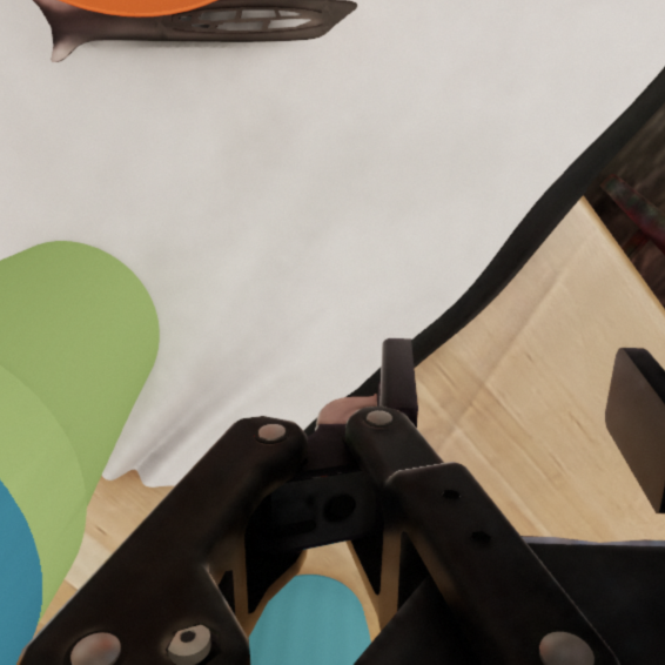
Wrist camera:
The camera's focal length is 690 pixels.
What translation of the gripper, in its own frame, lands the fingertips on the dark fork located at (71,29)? Left: 13.9 cm / up: 8.0 cm / forward: 10.5 cm.
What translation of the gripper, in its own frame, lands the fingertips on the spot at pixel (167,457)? Left: 12.3 cm / down: 8.6 cm / forward: 9.4 cm.
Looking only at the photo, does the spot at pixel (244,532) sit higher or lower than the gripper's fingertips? Lower.
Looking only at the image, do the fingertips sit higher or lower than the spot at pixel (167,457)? Higher.
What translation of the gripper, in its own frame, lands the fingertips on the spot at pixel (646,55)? Right: 6.7 cm / up: 7.1 cm / forward: 12.5 cm.
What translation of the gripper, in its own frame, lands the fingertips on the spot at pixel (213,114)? Left: 9.3 cm / up: 5.2 cm / forward: 10.6 cm.
